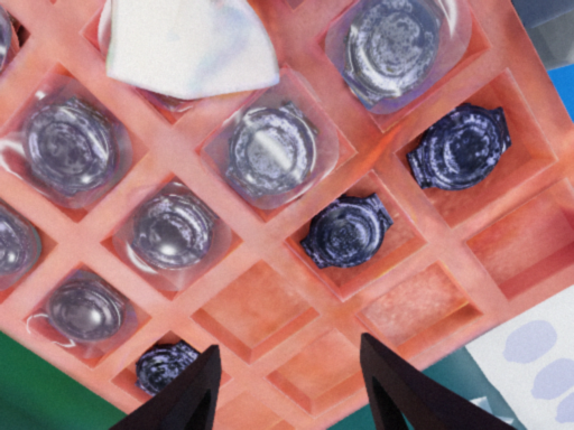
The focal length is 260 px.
Question: Judging from the image, how far is the point at (296, 1) from the dark round watch @ (340, 233)? (Unit: cm) Roughly is fine.
Answer: approx. 12 centimeters

Question: Judging from the image, how far is the point at (515, 420) from the point at (17, 0)? (Unit: cm) Roughly is fine.
Answer: approx. 45 centimeters

Question: Judging from the image, how far is the point at (336, 326) from the point at (293, 16)? (Unit: cm) Roughly is fine.
Answer: approx. 18 centimeters

Question: Judging from the image, how far is the point at (470, 183) from the point at (168, 164)? (Unit: cm) Roughly is fine.
Answer: approx. 17 centimeters

Question: Depth of the point at (336, 326) from the viewer? (Unit: cm) Roughly is fine.
Answer: approx. 17 centimeters

Question: Depth reading at the point at (168, 164)? (Unit: cm) Roughly is fine.
Answer: approx. 14 centimeters

